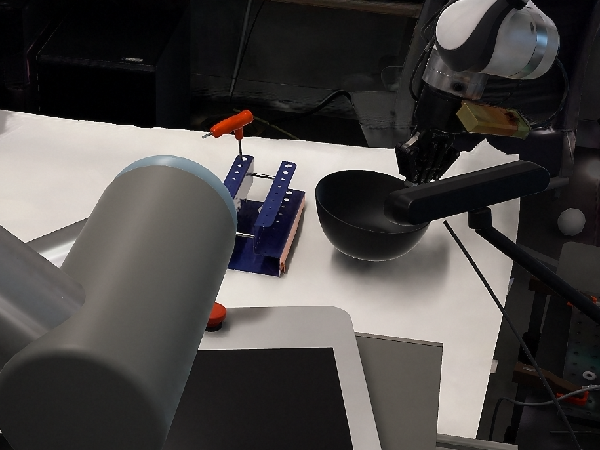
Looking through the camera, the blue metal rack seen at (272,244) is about 1.70 metres away.
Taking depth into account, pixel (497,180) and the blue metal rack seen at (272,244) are 0.64 metres apart.
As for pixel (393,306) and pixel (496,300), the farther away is pixel (393,306).
